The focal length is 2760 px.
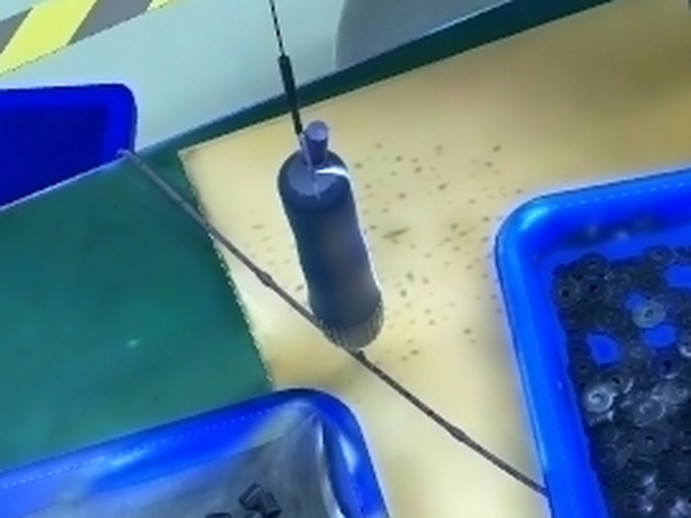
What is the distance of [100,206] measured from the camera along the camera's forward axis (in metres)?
1.336

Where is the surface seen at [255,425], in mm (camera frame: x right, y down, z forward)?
(-40, 73, 1217)

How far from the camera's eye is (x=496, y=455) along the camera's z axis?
1.225 metres

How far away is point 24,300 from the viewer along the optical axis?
130.8 cm

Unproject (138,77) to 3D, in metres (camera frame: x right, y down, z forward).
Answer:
(-0.178, -0.156, 2.386)

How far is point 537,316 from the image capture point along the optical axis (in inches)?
48.53

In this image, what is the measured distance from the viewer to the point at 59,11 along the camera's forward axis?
8.005 ft

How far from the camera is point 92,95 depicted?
194.1 cm

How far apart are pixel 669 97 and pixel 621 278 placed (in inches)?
4.47

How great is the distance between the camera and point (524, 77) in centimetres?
135.0

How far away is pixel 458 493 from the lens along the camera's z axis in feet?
3.988

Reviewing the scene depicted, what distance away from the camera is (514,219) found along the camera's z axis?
1258 millimetres

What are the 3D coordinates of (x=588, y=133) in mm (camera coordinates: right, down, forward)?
(117, -61, 1325)
